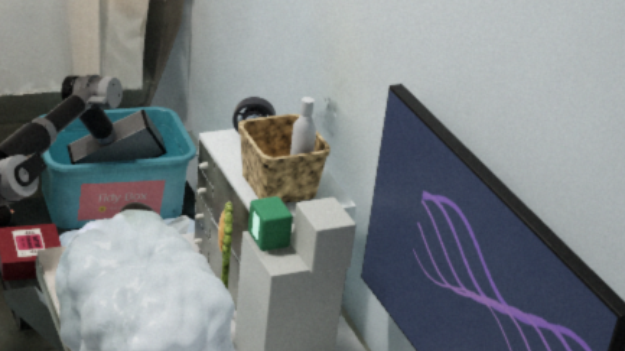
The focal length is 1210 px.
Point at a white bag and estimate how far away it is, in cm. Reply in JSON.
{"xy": [166, 341], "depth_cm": 143.6}
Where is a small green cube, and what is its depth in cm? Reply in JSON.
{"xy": [267, 215], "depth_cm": 147.6}
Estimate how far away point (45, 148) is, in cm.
186.2
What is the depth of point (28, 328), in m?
1.997
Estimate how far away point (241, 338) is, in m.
1.599
